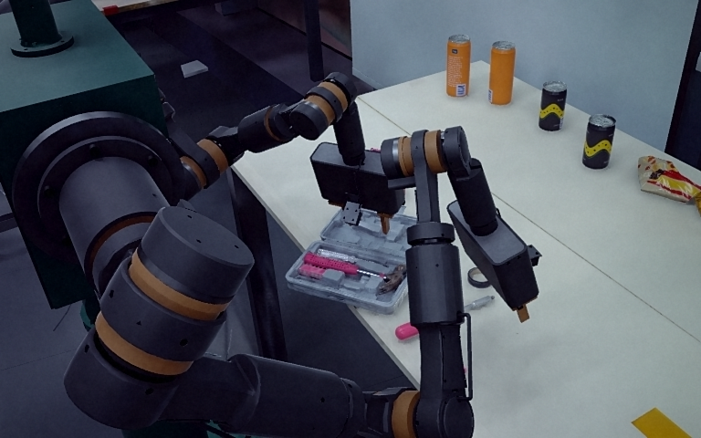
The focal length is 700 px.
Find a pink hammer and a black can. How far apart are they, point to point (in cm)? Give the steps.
Pink hammer: pixel (312, 258), depth ≈ 121.4 cm
Black can: pixel (598, 123), depth ≈ 139.6 cm
Offset across the image ≈ 61.4 cm
Depth offset = 139.6 - 121.4 = 18.2 cm
Total distance = sqrt(offset across the image^2 + depth offset^2) = sqrt(61.4^2 + 18.2^2) = 64.0 cm
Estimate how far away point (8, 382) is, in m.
2.054
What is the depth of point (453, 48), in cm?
167.9
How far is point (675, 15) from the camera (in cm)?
145.4
